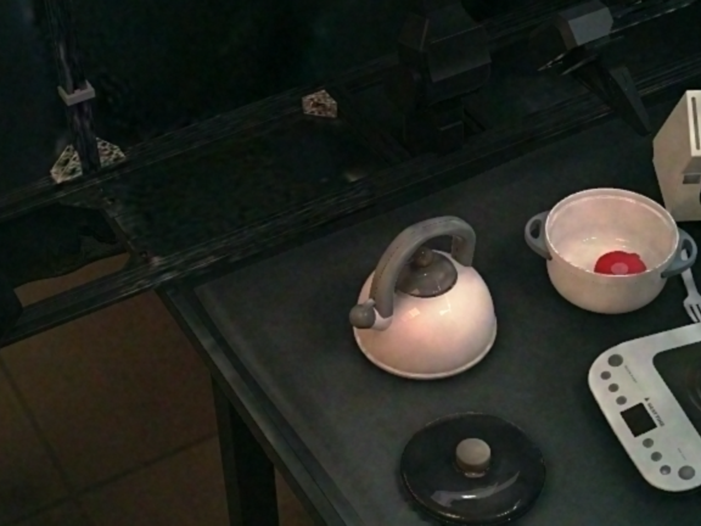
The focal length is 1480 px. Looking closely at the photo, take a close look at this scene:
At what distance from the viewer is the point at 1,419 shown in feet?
7.397

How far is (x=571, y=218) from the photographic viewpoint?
1364 mm

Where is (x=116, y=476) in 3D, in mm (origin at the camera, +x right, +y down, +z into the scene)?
(-344, 314, 2169)

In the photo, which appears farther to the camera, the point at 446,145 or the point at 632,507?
the point at 446,145

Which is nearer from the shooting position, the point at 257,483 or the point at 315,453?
the point at 315,453

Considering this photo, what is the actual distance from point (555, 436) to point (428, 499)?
5.15 inches

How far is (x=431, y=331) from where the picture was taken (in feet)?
4.077

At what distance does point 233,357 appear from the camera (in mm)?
1296

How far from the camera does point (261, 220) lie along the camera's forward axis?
4.585ft

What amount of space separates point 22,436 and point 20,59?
0.990m

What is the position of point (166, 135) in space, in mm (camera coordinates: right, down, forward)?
(-187, -129, 1496)

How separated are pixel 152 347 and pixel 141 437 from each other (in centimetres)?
18.7

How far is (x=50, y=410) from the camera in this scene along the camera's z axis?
2265 mm

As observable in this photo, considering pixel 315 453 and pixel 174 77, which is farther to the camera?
pixel 174 77

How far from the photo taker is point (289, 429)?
1.235m

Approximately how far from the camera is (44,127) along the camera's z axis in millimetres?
1425

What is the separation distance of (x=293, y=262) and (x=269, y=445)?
216 millimetres

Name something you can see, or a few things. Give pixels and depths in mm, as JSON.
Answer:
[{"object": "white fork", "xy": [687, 277], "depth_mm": 1346}, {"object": "white kettle", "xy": [421, 352], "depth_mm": 1249}, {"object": "black round cookware", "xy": [487, 474], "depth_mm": 1173}, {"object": "white pot", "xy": [639, 227], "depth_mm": 1365}]
